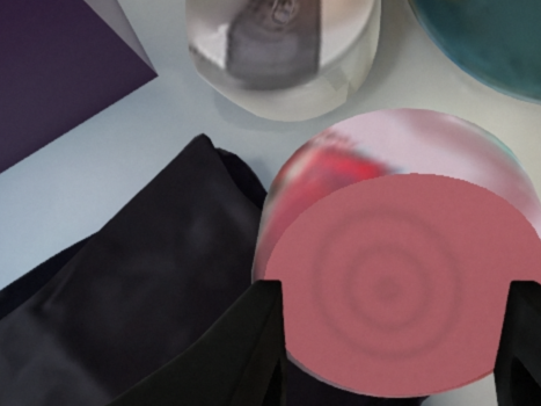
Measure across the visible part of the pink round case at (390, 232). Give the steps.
Actual span ≈ 4.8 cm
Edge pixels: (338, 123), (465, 385)
Apparent span = √((465 − 338)² + (385 − 123)²) = 291 px
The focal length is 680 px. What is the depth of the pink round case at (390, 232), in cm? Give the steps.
Distance from the camera = focal length × actual span / apparent span = 680 × 4.8 / 291 = 11.2 cm
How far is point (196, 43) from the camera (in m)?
0.295
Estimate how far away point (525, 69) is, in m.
0.337
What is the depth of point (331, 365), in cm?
11.2
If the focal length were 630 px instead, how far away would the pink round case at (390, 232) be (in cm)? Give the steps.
Distance from the camera = focal length × actual span / apparent span = 630 × 4.8 / 291 = 10.4 cm
